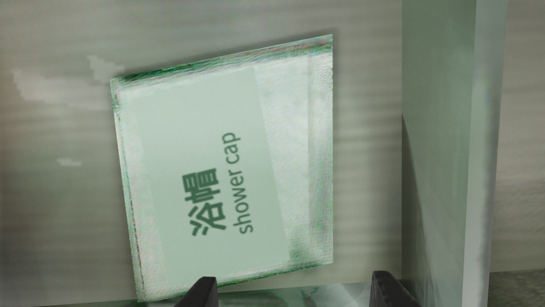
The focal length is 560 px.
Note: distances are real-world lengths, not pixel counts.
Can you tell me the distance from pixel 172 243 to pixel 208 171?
37 millimetres

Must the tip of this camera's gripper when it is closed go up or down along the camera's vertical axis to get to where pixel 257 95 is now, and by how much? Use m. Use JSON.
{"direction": "up", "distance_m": 0.050}

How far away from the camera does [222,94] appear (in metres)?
0.209

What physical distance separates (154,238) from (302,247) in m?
0.061

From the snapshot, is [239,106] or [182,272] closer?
[239,106]

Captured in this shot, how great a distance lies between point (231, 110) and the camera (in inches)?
8.33

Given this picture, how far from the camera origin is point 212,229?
0.230 metres

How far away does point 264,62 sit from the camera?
20.7cm

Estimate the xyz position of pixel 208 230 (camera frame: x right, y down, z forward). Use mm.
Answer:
(-26, 31, 230)

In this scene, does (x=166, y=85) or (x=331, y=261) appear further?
(x=331, y=261)

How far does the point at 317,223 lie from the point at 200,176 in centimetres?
5.1

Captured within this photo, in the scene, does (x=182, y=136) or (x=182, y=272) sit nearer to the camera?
(x=182, y=136)

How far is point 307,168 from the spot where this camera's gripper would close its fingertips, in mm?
110

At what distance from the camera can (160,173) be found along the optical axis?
222 mm

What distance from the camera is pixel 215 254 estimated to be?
234mm

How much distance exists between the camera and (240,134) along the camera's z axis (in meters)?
0.215

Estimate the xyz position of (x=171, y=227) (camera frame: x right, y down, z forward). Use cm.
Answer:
(-4.1, 3.0, 23.1)

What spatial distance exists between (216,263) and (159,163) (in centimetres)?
4.9

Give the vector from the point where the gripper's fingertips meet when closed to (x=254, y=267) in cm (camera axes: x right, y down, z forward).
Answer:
(-1.1, 1.9, 12.4)

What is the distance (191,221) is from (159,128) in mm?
41

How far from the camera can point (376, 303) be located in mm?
101

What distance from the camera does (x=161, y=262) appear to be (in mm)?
237

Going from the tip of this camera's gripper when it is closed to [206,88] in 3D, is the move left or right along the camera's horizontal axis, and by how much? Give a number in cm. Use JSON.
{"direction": "left", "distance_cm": 2.9}

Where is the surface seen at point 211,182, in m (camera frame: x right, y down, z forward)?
(-0.024, 0.011, 0.223)

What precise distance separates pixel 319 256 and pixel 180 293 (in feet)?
0.207
